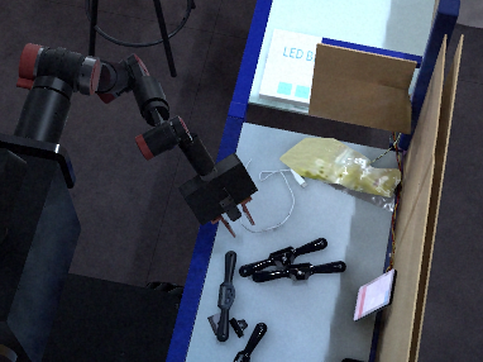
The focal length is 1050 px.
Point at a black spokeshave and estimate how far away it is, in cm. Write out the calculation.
Position in the image: (232, 261)
Edges: (221, 341), (231, 250)
Size in pixels = √((231 - 221)² + (341 - 250)²) = 92 px
Real size ≈ 20.6 cm
Distance from the camera = focal length × real size / size in pixels = 1050 × 20.6 / 92 = 235.1 cm
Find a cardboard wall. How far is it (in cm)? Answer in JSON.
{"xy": [417, 179], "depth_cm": 210.4}
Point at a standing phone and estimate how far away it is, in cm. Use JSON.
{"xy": [366, 301], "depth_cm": 225.1}
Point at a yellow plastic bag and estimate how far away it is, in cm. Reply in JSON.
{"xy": [362, 180], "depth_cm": 241.7}
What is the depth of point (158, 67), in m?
3.38
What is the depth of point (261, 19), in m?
2.62
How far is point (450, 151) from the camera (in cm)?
332.6
